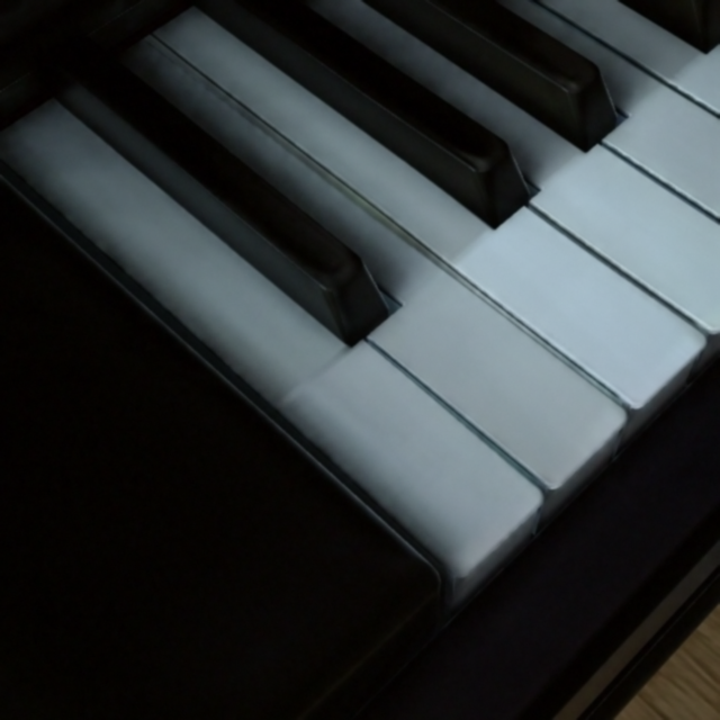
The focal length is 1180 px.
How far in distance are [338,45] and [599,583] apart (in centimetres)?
12.7

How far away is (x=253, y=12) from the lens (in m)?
0.266

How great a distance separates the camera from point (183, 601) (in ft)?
0.625

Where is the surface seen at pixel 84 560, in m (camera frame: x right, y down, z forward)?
(-0.046, 0.033, 0.195)

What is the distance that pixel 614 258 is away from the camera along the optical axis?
0.776ft

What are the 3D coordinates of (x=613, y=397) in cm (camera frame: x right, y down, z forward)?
(4.8, 0.7, 22.3)

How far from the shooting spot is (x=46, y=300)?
0.223m

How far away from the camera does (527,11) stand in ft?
0.906

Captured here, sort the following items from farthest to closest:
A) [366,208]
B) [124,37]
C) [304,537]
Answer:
[124,37] → [366,208] → [304,537]

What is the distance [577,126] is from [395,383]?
0.236ft

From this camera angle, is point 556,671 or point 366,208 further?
point 366,208

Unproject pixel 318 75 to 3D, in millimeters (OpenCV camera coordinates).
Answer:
(-9, -63, 260)

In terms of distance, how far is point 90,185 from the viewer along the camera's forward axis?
0.834 ft

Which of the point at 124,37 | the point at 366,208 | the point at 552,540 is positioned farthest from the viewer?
the point at 124,37

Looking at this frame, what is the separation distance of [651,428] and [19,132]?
0.499 feet

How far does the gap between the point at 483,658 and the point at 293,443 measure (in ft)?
0.172

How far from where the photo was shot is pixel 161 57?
0.900 feet

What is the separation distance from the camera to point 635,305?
0.230 metres

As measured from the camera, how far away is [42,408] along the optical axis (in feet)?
0.691

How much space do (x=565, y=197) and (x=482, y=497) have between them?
0.236 feet

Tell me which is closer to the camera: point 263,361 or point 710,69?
point 263,361

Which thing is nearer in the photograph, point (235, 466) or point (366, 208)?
point (235, 466)
